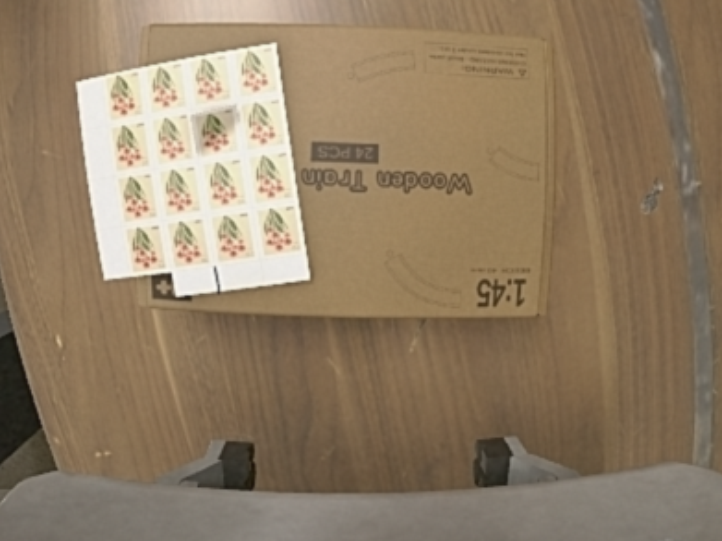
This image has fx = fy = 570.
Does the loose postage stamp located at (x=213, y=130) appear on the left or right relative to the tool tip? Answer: left
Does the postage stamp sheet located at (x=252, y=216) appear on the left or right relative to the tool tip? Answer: left
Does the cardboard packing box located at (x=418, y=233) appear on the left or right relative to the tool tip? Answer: right
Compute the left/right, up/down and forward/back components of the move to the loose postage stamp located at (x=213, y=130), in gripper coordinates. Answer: left: 6.7 cm, up: 12.0 cm and forward: 7.5 cm
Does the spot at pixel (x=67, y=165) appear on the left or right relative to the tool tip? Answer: left
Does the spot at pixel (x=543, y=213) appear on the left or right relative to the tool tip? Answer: right
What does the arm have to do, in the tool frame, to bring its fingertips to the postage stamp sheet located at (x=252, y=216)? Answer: left: 5.0 cm, up: 8.0 cm and forward: 7.9 cm
